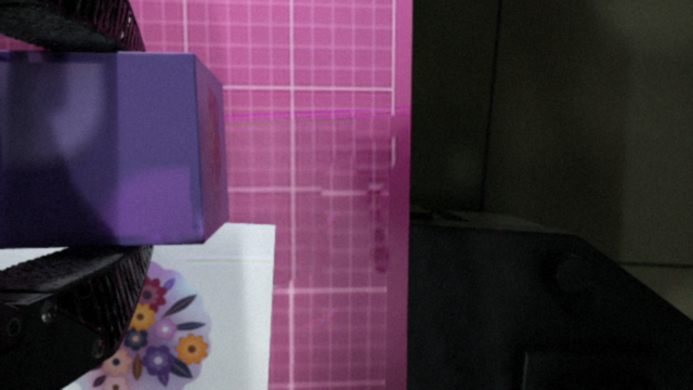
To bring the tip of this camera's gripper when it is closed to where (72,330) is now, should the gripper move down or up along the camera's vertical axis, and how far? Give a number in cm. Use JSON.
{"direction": "down", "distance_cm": 5.0}

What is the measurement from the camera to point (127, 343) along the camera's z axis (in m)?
0.26

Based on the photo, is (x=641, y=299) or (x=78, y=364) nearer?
(x=78, y=364)

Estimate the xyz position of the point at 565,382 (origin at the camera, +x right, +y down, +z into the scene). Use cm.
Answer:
(30.4, 26.0, 72.6)

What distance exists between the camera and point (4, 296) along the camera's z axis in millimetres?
122

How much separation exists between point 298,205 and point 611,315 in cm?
68.5

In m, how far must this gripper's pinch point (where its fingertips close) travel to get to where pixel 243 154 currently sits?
0.07

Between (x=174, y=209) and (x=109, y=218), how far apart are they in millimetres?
19

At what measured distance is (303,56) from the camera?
25.4 centimetres

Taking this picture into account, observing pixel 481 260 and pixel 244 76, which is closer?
pixel 244 76

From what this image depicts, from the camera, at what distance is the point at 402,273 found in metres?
0.27

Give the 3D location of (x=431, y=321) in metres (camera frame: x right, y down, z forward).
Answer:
(0.122, 0.181, 0.751)

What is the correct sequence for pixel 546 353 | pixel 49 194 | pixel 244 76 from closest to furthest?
pixel 49 194 < pixel 244 76 < pixel 546 353

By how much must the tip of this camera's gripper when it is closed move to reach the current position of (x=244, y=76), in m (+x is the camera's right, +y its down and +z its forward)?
(0.026, -0.041, 0.057)

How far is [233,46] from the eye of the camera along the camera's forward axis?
0.25m

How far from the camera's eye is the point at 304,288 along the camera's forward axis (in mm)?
265

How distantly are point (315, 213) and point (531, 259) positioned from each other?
22.62 inches

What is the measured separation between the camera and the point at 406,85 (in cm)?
26.0

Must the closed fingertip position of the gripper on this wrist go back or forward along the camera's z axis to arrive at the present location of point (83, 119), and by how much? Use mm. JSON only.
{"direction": "back", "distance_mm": 41}

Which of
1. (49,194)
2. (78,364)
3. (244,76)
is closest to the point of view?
(78,364)

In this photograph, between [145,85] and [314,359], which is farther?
[314,359]

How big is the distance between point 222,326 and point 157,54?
0.495 feet

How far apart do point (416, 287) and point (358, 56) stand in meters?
0.53

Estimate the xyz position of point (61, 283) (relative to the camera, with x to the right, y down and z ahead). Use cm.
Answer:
(-7.0, 2.2, 12.9)

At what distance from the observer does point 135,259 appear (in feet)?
0.55

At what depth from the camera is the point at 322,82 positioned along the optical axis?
0.26 meters

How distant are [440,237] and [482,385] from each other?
0.754 ft
